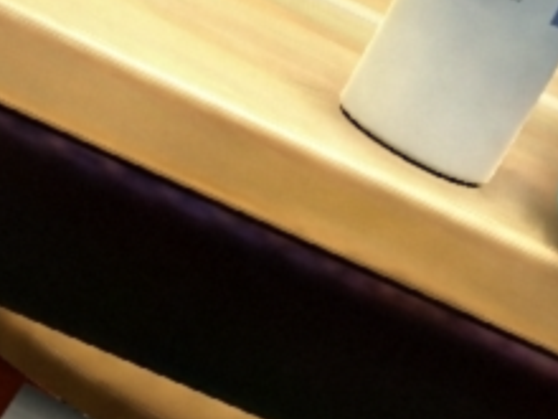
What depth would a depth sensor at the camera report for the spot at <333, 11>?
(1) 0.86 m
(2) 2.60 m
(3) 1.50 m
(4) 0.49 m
(3)
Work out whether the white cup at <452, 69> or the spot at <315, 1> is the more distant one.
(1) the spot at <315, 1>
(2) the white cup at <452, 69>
(1)
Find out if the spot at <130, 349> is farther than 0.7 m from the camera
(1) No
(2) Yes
(2)
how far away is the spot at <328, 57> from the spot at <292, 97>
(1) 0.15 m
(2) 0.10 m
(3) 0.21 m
(2)
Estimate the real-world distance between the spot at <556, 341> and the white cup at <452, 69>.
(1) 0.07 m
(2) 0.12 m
(2)
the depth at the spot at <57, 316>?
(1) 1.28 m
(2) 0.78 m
(1)
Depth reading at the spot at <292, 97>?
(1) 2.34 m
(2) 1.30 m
(2)
